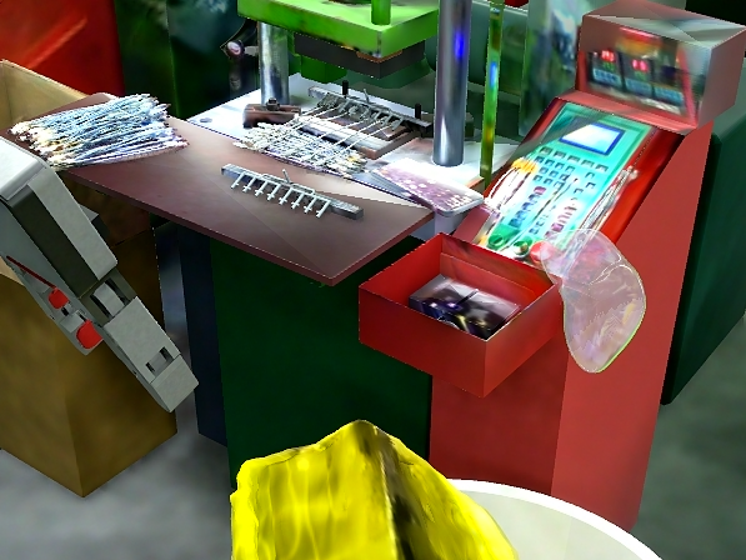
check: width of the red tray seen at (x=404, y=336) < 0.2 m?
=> No
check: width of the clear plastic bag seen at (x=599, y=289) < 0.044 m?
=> No
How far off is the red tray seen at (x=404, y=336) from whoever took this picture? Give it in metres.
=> Depth: 1.37 m.
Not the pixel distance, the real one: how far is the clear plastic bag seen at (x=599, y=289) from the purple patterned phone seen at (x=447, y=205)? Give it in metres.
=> Just about 0.26 m.
